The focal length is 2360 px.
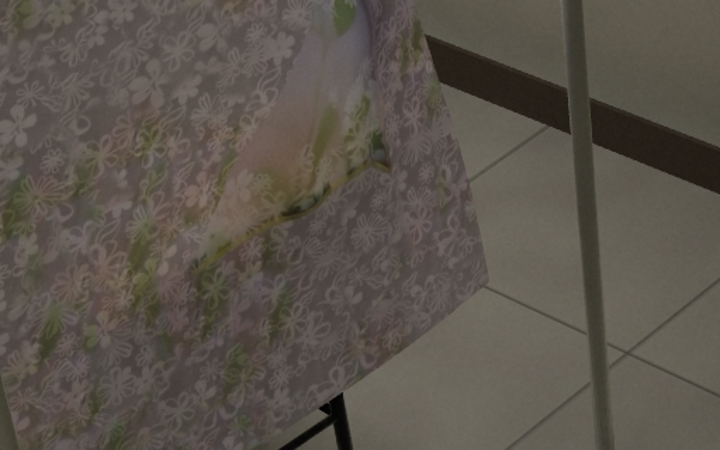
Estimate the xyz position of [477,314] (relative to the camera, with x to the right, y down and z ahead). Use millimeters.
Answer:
(215, 163, 4314)

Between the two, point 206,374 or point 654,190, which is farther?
point 654,190

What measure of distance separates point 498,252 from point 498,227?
83mm

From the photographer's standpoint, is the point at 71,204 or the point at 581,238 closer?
the point at 71,204

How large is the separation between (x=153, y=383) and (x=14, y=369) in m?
0.26

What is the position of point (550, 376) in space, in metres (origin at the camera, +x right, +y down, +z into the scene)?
(0.335, 0.266, 4.143)

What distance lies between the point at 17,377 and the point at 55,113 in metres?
0.37

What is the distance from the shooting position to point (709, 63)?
173.10 inches

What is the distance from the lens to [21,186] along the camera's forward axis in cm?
297.6

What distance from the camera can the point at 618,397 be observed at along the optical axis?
407.4 cm

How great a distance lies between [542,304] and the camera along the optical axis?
4.32 meters

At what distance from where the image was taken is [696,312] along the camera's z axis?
424.2 centimetres

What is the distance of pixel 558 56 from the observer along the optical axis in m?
4.69

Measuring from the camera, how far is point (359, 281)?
3497 mm

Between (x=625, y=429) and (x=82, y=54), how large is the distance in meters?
1.43

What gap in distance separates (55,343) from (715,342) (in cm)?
147.2

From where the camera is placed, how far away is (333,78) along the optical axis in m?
3.31

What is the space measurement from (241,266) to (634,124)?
149.6 cm

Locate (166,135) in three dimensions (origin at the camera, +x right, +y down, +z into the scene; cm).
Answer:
(-25.6, -11.8, 312.2)

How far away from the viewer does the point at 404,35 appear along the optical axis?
3428mm

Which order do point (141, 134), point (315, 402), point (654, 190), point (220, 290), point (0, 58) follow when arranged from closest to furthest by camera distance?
point (0, 58)
point (141, 134)
point (220, 290)
point (315, 402)
point (654, 190)

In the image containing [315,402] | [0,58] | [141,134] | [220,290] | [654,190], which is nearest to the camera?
[0,58]

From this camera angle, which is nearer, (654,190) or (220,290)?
(220,290)
